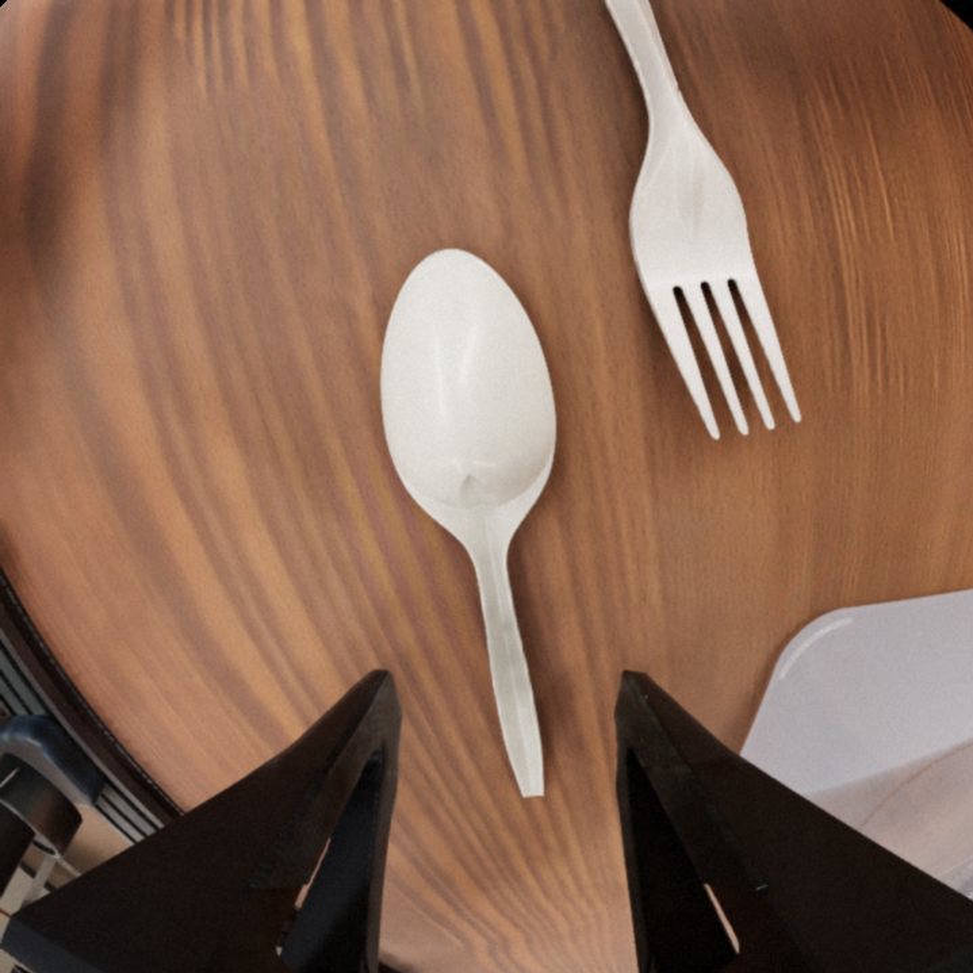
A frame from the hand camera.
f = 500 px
You're trying to reach the spot at pixel (929, 433). Move left or right?
A. left B. right
Answer:
B
Tell me how to nudge the arm so it's aiming right at the white fork.
A. 4 cm right / 9 cm up B. 4 cm left / 9 cm down C. 4 cm right / 9 cm down D. 4 cm left / 9 cm up
Answer:
A
How much more forward travel do the fingers need to be level with the white fork?
A. 3 cm B. 2 cm
Answer:
A
How much approach distance remains between the fingertips and the white spoon at pixel (481, 397)?
A. 1 cm B. 2 cm
Answer:
B
right of the claw: the spot at pixel (738, 126)?
A. No B. Yes
Answer:
B
For alignment with the spot at pixel (451, 809), is a rightward move of the end effector required?
A. No B. Yes
Answer:
A
